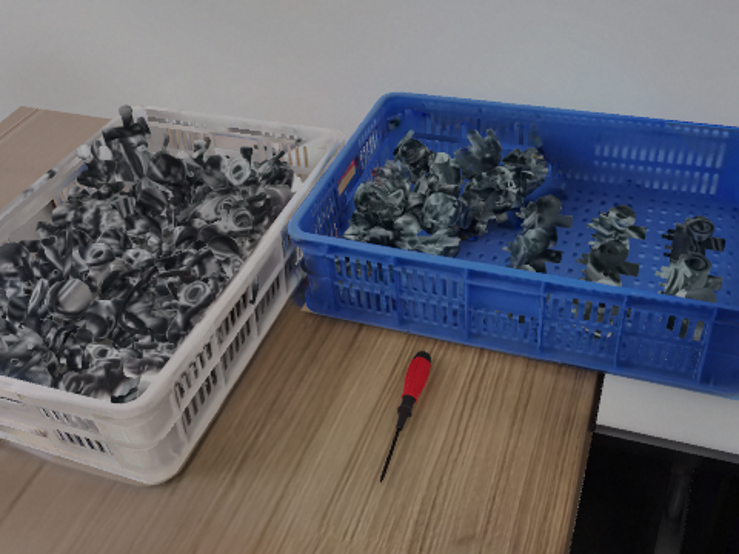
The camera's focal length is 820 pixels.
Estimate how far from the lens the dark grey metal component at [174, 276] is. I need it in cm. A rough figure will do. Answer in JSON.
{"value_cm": 95}
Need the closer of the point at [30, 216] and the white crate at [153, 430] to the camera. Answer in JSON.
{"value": "white crate at [153, 430]"}
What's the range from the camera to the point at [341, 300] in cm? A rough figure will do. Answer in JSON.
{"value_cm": 113}
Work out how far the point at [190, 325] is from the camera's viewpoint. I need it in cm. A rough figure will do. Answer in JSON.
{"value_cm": 97}
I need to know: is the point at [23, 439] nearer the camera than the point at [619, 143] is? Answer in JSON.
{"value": true}
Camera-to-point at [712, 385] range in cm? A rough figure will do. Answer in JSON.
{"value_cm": 98}
